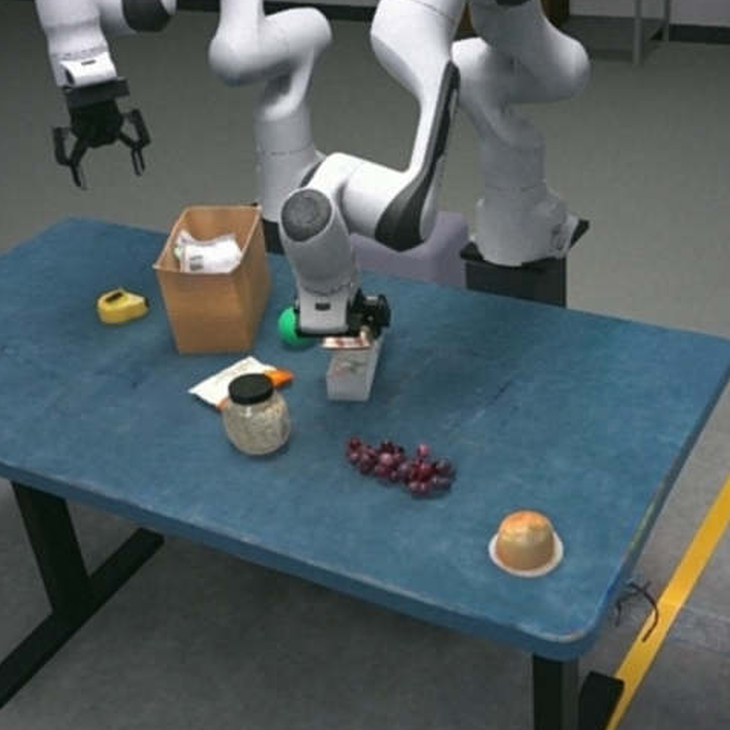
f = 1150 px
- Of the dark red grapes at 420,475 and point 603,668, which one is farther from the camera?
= point 603,668
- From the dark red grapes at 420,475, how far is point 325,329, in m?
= 0.24
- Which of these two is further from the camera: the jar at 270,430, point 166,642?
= point 166,642
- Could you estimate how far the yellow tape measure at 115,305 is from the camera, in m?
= 2.01
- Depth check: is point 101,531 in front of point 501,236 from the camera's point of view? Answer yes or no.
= No
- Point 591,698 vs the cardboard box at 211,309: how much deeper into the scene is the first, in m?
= 0.28
